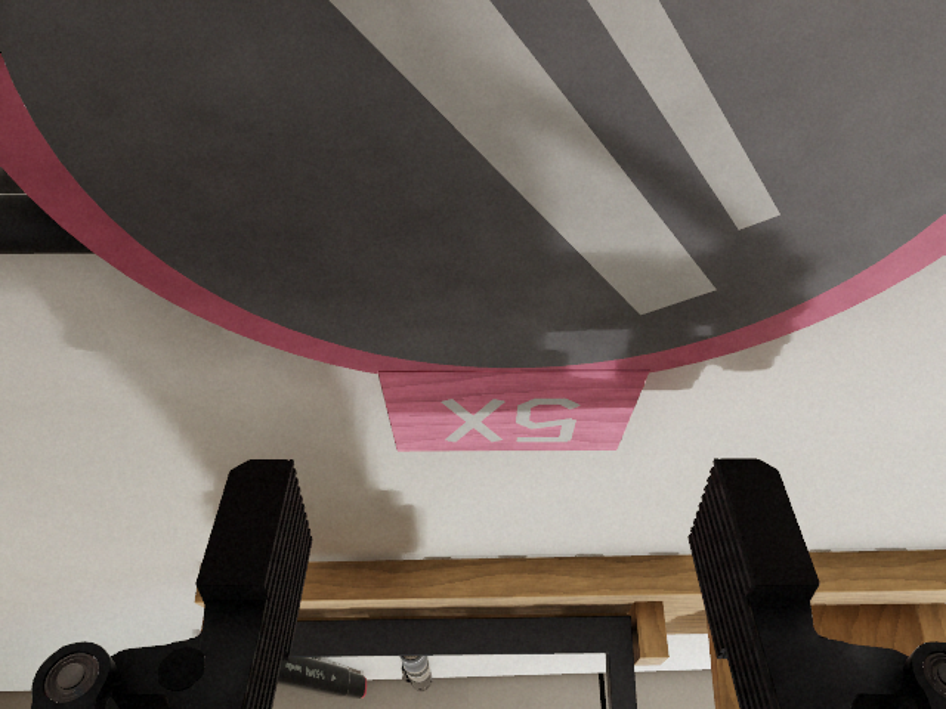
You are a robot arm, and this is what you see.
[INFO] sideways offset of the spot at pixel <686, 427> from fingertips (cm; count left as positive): -3.5
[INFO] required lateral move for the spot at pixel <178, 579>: left
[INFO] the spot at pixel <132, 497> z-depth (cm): 17.3
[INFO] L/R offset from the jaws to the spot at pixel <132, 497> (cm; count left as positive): 8.0
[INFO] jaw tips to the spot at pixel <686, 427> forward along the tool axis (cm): 3.4
